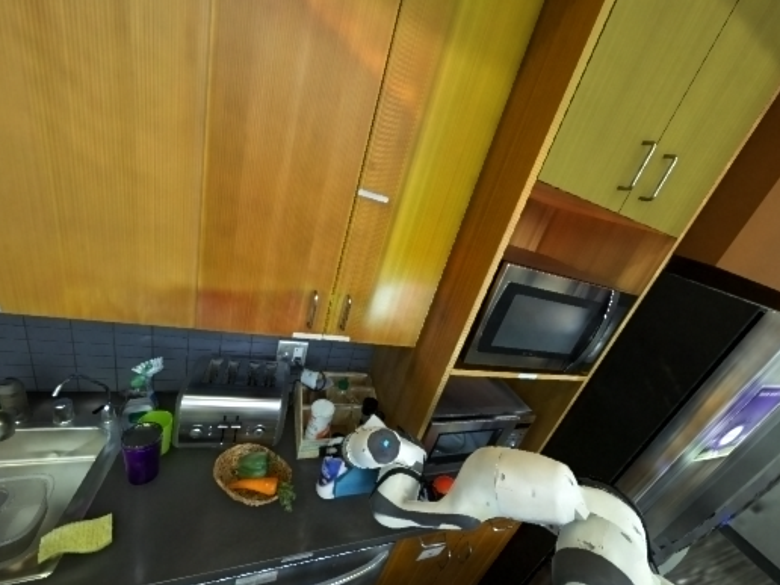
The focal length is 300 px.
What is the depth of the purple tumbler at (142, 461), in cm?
80.5
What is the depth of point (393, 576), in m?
1.091
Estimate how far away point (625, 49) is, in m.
0.569
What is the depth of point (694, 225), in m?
0.856
